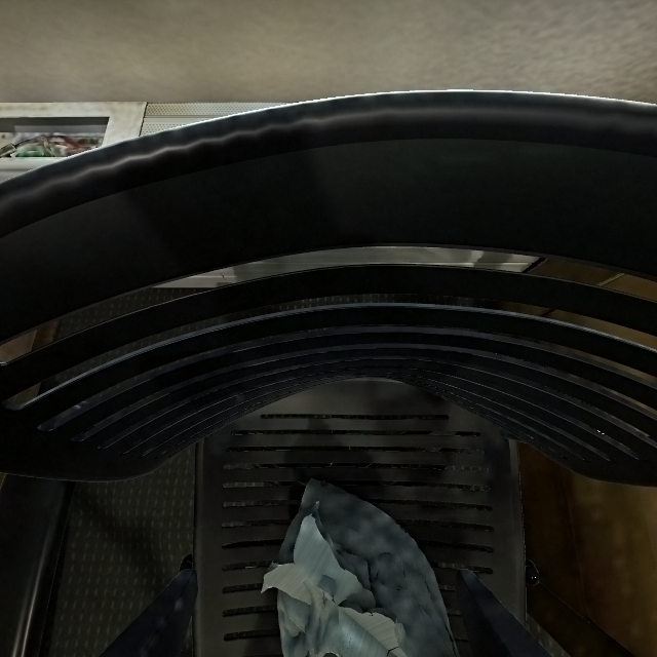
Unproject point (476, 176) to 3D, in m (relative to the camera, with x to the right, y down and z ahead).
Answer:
(0.054, -0.055, 0.109)

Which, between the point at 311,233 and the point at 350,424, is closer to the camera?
the point at 311,233

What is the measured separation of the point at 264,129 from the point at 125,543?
3.695ft

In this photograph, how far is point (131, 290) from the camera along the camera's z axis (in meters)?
0.122

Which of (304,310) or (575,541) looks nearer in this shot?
(304,310)

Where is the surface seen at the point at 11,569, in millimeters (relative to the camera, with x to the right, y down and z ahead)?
(-220, 167, 209)

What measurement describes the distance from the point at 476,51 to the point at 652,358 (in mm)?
476

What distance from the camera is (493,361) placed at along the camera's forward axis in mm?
207

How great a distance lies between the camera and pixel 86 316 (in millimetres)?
1011

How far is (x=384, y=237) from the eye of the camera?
12.8cm

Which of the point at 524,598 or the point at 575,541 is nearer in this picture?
the point at 524,598

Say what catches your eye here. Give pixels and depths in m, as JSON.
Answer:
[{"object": "black office chair", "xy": [339, 370], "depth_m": 0.255}]

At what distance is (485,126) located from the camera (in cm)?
9.8

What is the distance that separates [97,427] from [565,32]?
26.40 inches

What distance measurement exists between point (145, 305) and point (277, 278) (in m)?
1.068

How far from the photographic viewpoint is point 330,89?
463 mm

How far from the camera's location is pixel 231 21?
0.382 m

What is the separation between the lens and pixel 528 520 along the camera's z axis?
693 millimetres
